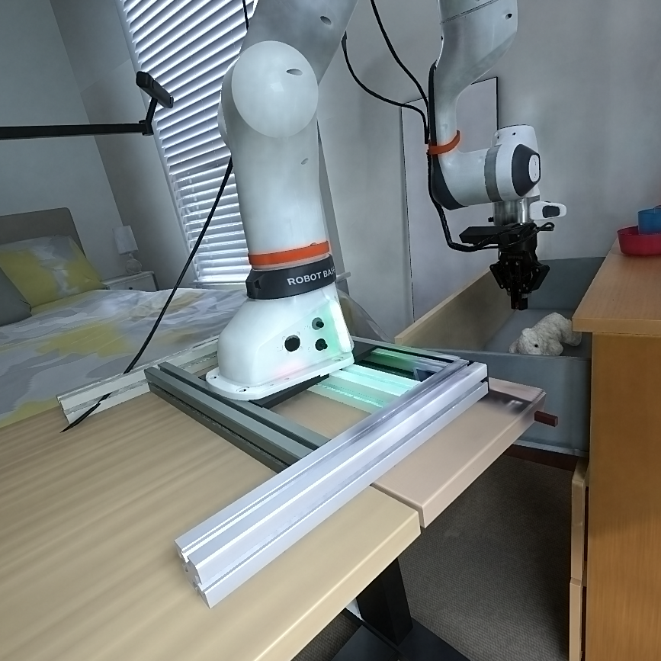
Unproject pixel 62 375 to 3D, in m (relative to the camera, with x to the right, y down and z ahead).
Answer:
(-0.646, 0.109, 1.048)

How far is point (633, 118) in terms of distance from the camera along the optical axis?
121.4cm

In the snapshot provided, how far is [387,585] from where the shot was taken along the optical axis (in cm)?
81.2

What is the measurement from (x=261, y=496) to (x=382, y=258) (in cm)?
159.8

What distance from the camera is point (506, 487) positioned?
1.380 meters

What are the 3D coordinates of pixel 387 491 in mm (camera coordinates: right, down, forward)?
(53, 150, 405)

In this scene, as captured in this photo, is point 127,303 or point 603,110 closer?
point 603,110

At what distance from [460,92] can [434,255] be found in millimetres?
936

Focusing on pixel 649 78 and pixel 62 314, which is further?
pixel 62 314

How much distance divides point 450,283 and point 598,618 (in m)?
1.100

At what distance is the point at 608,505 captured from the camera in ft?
2.296

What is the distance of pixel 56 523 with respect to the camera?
0.434 m

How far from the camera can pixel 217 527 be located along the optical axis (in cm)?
33.4

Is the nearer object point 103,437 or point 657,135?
point 103,437

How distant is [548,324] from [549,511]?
0.576 m

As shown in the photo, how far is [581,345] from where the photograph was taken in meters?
1.097

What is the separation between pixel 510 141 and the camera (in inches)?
30.76
